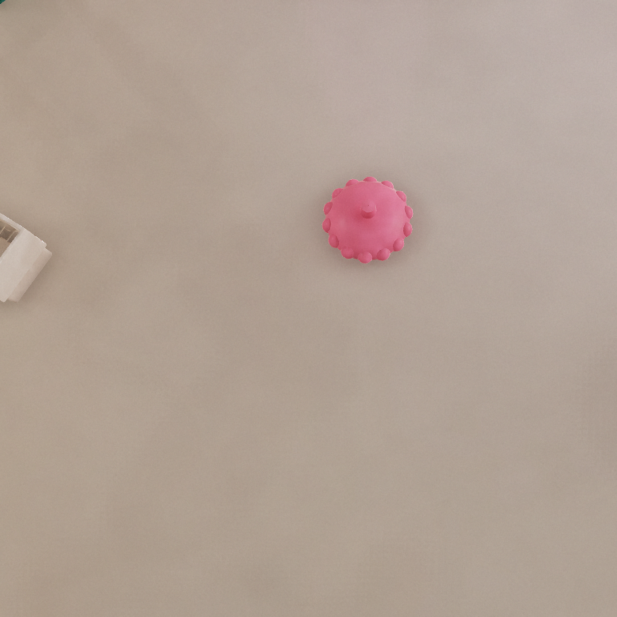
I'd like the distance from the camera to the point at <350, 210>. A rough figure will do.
18 centimetres
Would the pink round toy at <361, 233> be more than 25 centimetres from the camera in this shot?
No
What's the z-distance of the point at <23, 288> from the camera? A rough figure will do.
19 centimetres
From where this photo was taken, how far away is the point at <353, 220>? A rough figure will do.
18 centimetres
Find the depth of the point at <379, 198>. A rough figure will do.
18 centimetres
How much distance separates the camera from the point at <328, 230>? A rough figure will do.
18 centimetres
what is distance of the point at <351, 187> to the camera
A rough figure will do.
18 centimetres
